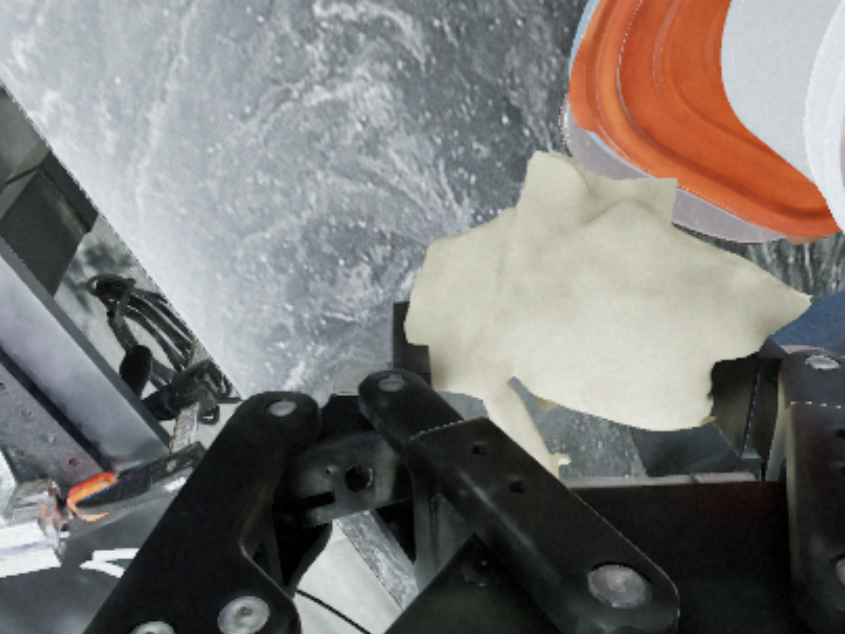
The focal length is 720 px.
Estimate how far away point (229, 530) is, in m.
0.091
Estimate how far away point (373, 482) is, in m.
0.123
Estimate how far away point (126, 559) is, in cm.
58.6
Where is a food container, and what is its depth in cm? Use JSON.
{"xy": [710, 224], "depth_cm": 29.6}
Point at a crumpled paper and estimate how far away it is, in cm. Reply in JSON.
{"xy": [588, 254], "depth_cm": 13.2}
